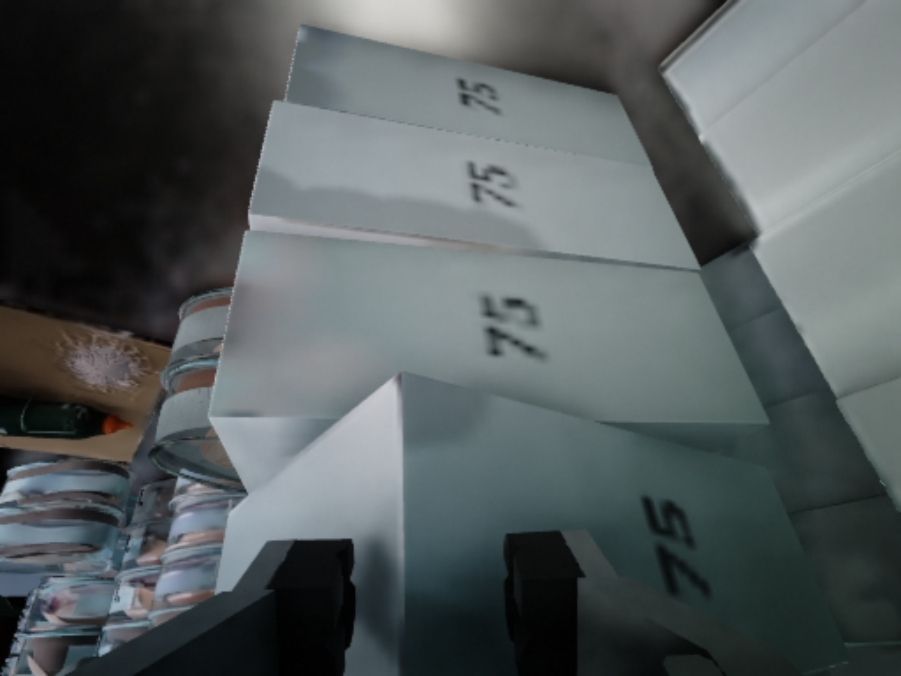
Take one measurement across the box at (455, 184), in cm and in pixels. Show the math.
Actual span ~ 16.9 cm
Endpoints: (258, 164), (670, 206)
Span in the image = sqrt((670 - 258)**2 + (206 - 164)**2) = 414 px
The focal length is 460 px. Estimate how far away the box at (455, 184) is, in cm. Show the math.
Distance = focal length * actual span / span in the image = 460 * 16.9 / 414 = 18.8 cm
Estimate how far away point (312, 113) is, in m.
0.182
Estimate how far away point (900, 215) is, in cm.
14.0
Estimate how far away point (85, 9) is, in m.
0.209
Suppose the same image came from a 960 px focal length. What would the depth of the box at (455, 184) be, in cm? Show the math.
Distance = focal length * actual span / span in the image = 960 * 16.9 / 414 = 39.2 cm
